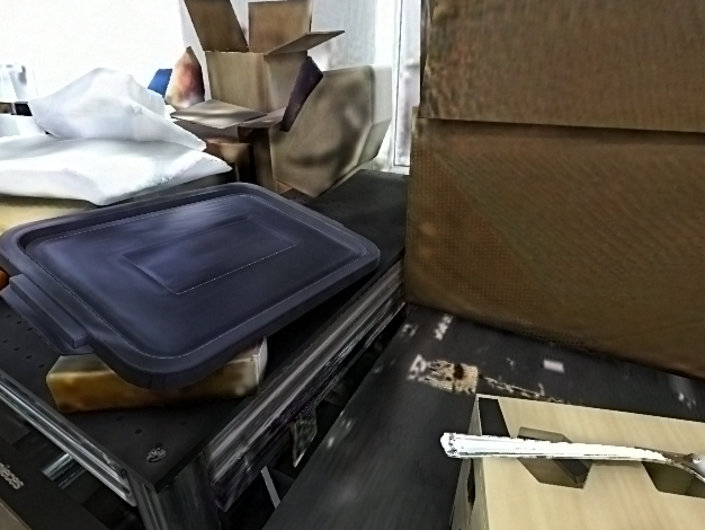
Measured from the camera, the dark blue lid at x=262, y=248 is 0.506 meters away.
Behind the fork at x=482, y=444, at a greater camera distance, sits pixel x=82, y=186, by 0.199 meters.
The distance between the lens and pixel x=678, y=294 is 0.482 meters.
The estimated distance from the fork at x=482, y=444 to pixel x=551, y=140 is 0.347 meters.
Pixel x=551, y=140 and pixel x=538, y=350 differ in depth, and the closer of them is pixel x=551, y=140.
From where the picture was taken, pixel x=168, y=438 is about 0.322 meters away.
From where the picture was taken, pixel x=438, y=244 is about 0.582 meters away.
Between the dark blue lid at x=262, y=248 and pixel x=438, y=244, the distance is 0.232 meters.
